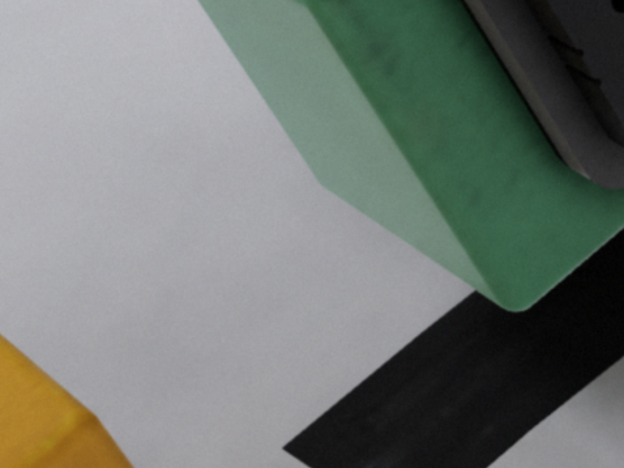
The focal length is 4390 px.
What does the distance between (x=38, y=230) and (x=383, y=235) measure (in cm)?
6.1

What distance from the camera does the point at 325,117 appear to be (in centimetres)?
47.6

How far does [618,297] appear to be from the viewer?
496 mm

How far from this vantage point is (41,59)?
607 mm

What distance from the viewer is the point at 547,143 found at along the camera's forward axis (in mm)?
462

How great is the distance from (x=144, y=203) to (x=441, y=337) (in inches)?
2.73

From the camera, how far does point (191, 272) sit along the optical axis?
54.6 centimetres

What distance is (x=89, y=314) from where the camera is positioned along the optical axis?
55.1cm

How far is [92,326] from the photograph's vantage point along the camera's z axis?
0.548 metres

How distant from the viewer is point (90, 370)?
1.774 feet

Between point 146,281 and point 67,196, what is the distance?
3.0 centimetres

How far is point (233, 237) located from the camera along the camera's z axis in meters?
0.547

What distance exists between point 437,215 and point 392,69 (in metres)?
0.020

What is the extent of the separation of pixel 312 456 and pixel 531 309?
0.030m

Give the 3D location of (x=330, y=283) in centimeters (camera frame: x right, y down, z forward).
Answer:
(0.2, 0.6, 52.8)

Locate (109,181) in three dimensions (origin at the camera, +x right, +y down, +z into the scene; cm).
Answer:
(-2.7, -0.7, 57.3)

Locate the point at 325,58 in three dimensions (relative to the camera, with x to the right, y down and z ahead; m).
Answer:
(0.001, -0.018, 0.456)

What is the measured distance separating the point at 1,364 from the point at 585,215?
0.064m
